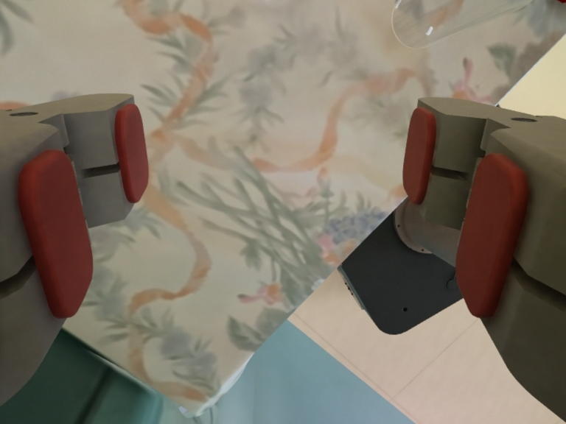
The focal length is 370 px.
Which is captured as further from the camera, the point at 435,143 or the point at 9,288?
the point at 435,143

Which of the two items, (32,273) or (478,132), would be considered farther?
(478,132)

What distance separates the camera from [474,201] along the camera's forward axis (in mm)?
77

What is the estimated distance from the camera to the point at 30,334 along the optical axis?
0.199ft

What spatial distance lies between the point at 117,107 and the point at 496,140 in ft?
0.343

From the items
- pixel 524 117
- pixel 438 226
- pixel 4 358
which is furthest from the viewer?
pixel 438 226

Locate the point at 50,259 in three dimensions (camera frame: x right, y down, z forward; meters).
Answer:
(-0.040, 0.008, 0.063)

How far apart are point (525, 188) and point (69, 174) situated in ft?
0.275

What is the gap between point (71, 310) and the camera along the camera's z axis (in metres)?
0.070

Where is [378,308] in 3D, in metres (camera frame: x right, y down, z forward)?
(0.234, 0.235, 0.903)

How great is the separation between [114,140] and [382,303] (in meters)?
0.880

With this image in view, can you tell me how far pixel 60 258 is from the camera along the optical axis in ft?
0.220

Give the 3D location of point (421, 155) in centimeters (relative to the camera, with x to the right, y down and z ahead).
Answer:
(4.5, -1.8, 11.9)

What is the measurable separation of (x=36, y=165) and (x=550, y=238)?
0.082 m

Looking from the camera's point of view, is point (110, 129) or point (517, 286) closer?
point (517, 286)

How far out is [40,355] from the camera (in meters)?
0.063

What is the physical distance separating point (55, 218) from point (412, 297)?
94.0cm

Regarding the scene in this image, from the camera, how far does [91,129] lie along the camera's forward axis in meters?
0.103

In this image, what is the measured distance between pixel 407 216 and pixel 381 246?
0.098 metres

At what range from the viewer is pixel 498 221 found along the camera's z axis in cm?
6.5

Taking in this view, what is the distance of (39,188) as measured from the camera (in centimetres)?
6.1

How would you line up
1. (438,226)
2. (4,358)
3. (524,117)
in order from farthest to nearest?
(438,226), (524,117), (4,358)

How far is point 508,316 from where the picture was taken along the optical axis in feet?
0.210
